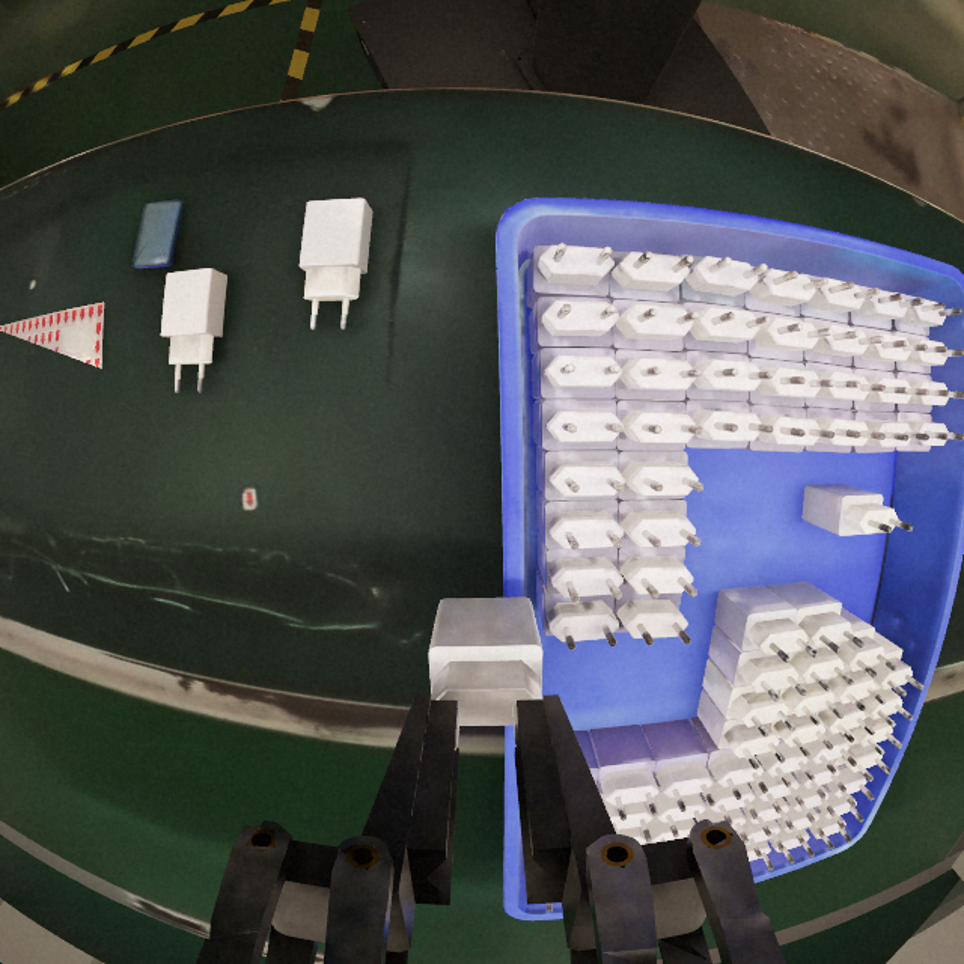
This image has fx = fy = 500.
Q: Estimate the distance from the fingertips to the white charger at (671, 324).
A: 0.186 meters
